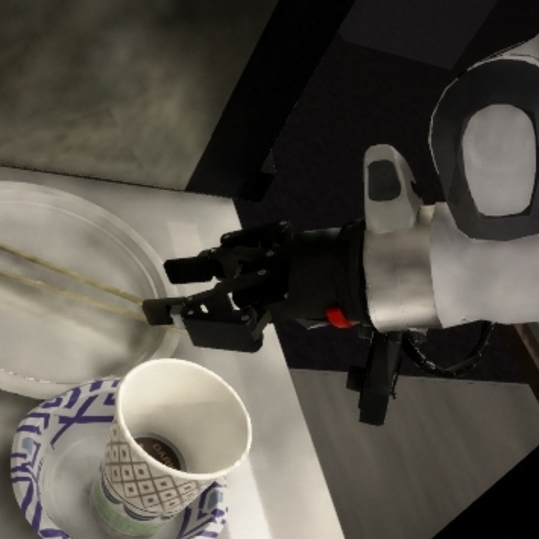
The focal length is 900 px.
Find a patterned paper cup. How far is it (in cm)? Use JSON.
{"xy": [129, 504], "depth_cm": 57.6}
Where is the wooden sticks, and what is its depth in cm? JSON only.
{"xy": [134, 298], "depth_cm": 73.7}
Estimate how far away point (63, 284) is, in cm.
74.2
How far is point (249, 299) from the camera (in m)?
0.66
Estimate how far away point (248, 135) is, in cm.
84.9
